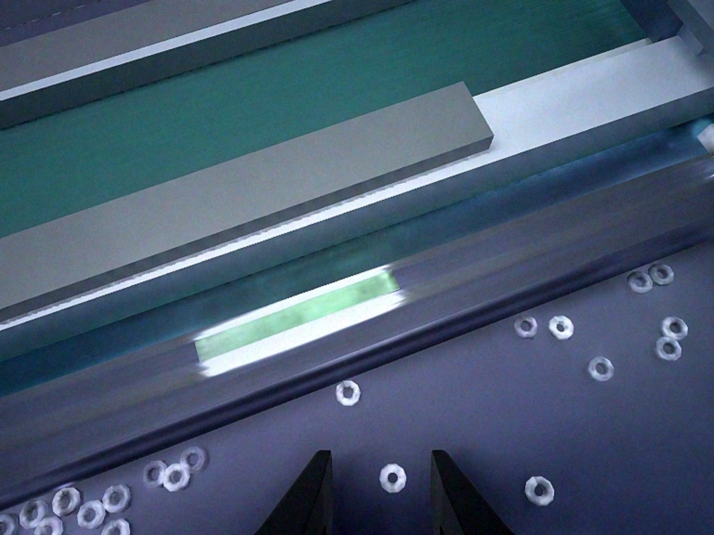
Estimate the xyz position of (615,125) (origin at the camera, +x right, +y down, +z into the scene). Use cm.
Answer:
(7.5, -4.1, 13.1)

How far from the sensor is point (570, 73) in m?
0.134

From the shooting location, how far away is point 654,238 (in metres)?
0.119

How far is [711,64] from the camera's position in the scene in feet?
0.435

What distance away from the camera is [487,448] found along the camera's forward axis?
112 millimetres

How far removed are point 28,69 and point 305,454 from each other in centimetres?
14.6

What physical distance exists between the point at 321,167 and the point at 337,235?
2.2 cm

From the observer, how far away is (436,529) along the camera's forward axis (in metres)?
0.094

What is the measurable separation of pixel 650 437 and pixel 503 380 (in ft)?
0.120

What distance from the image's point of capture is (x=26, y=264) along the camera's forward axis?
0.114 metres

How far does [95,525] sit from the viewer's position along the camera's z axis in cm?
10.8

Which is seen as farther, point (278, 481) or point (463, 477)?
point (278, 481)

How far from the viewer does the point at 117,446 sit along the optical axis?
10.9 centimetres

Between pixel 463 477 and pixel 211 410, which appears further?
pixel 211 410

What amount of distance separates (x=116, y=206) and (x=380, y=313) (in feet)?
0.244

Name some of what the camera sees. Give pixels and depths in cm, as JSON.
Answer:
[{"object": "small white ring", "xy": [401, 473], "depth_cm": 10.9}]

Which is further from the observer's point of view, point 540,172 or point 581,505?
point 540,172

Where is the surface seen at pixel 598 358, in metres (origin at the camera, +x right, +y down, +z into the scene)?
(0.061, 0.023, 0.116)
